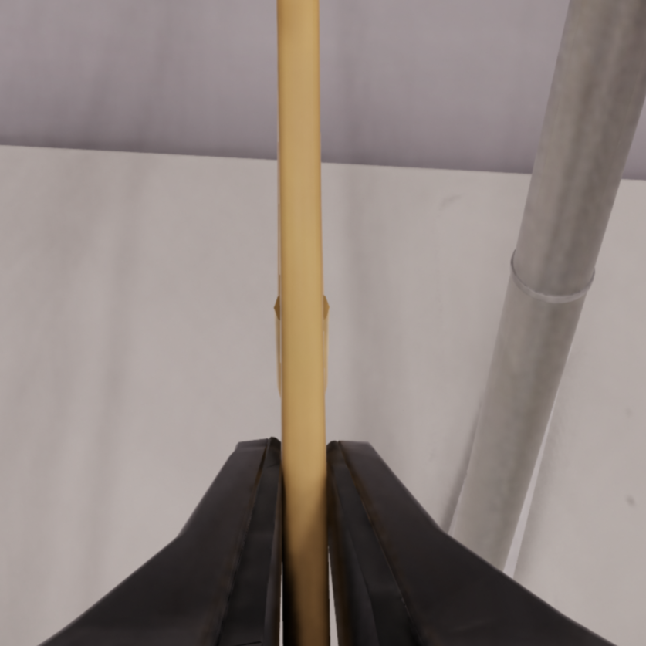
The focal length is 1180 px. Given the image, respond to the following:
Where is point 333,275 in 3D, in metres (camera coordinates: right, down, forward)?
(0.006, -0.026, 0.649)

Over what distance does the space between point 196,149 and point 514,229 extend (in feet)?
0.672

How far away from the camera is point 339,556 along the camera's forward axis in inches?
5.07

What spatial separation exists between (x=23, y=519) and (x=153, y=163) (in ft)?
0.785

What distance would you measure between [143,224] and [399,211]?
5.72 inches

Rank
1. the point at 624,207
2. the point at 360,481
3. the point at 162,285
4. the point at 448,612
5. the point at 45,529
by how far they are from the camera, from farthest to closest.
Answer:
1. the point at 624,207
2. the point at 162,285
3. the point at 45,529
4. the point at 360,481
5. the point at 448,612

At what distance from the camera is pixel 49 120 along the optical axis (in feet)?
2.374

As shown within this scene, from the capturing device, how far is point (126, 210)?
674 millimetres

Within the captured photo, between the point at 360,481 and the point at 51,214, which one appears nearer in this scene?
the point at 360,481

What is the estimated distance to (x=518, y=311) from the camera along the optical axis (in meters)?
0.330

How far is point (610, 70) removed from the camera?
0.857 feet

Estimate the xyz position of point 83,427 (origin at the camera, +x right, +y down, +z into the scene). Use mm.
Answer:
(-119, 52, 584)

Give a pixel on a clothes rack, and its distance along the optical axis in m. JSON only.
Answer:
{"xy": [522, 380], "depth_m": 0.349}

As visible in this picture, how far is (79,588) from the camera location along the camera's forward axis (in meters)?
0.531

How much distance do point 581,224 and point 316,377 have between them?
0.578ft

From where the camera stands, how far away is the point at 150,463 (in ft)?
1.877

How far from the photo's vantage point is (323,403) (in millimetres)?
137

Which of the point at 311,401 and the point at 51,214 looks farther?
the point at 51,214
